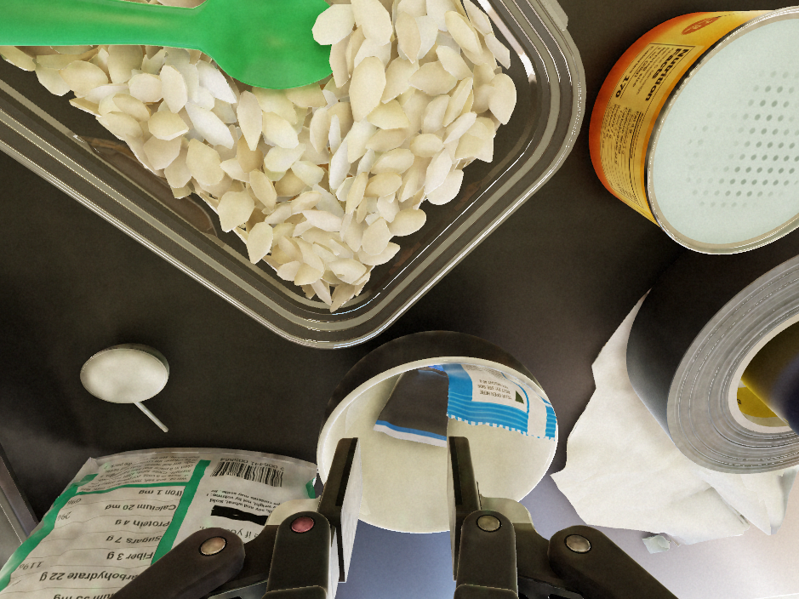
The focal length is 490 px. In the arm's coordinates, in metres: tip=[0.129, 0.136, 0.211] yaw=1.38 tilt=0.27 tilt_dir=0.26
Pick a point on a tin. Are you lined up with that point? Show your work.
Tin: at (773, 85)
Going straight down, the gripper lands at: (384, 288)
Offset right in the image ≈ 0.136 m
Offset up in the image ≈ 0.102 m
Image right, in the arm's axes = (cos(yaw), sin(yaw)) = (cos(1.38), sin(1.38)) = (0.190, 0.982)
Image up, in the arm's axes = (-sin(yaw), cos(yaw)) = (-0.982, 0.190)
Move = offset right × image right + offset up × image up = 0.136 × (0.190, 0.982) + 0.102 × (-0.982, 0.190) = (-0.074, 0.153) m
New position = tip + move = (0.129, 0.136) + (-0.074, 0.153) = (0.055, 0.289) m
Distance to move = √((-0.074)² + 0.153²) = 0.170 m
Lined up (within 0.02 m)? 0.170 ≥ 0.02, so no
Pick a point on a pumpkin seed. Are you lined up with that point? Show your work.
Pumpkin seed: at (128, 61)
Going straight down, the gripper lands at: (384, 288)
Offset right in the image ≈ -0.081 m
Offset up in the image ≈ 0.109 m
Image right, in the arm's axes = (cos(yaw), sin(yaw)) = (cos(1.38), sin(1.38)) = (0.190, 0.982)
Image up, in the arm's axes = (-sin(yaw), cos(yaw)) = (-0.982, 0.190)
Move = offset right × image right + offset up × image up = -0.081 × (0.190, 0.982) + 0.109 × (-0.982, 0.190) = (-0.122, -0.059) m
New position = tip + move = (0.129, 0.136) + (-0.122, -0.059) = (0.007, 0.077) m
Distance to move = √((-0.122)² + (-0.059)²) = 0.136 m
Lined up (within 0.02 m)? 0.136 ≥ 0.02, so no
